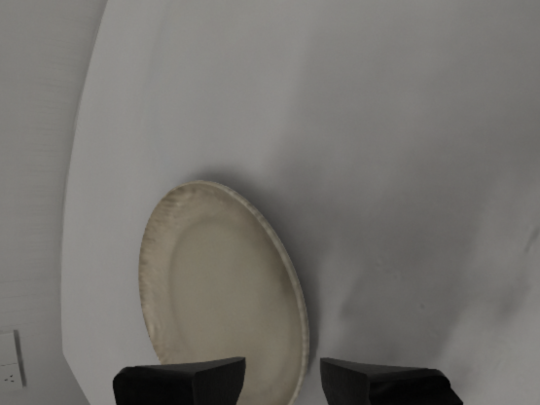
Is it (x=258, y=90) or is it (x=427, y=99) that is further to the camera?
(x=258, y=90)

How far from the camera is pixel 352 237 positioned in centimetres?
20.2

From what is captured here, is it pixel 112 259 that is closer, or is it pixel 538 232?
pixel 538 232

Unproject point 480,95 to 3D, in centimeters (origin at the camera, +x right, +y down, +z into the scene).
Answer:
(10.3, -5.2, 15.0)

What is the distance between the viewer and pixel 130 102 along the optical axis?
0.380 meters

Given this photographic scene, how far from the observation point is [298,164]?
8.91 inches

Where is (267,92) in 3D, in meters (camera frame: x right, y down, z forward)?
(-0.002, -0.076, 0.243)

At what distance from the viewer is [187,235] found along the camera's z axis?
0.974 feet

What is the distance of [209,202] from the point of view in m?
0.269

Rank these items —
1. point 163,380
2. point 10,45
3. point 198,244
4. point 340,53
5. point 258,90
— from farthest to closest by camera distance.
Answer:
point 10,45
point 198,244
point 258,90
point 340,53
point 163,380

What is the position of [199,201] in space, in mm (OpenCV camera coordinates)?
(-54, -1, 275)

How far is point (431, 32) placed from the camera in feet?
0.539

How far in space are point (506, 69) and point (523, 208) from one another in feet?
0.224

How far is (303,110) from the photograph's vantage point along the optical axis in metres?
0.223

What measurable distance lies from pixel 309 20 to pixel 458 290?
0.188 m

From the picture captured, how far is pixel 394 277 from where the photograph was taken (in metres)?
0.185

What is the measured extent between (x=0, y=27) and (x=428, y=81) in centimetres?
53.6

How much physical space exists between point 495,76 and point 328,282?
150 millimetres

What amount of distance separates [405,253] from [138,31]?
380 mm

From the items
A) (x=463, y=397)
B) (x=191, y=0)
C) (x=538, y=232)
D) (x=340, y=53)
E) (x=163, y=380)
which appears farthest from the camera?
(x=191, y=0)

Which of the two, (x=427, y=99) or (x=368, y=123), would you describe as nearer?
(x=427, y=99)

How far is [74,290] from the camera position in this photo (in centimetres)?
54.0

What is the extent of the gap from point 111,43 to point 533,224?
0.508 m
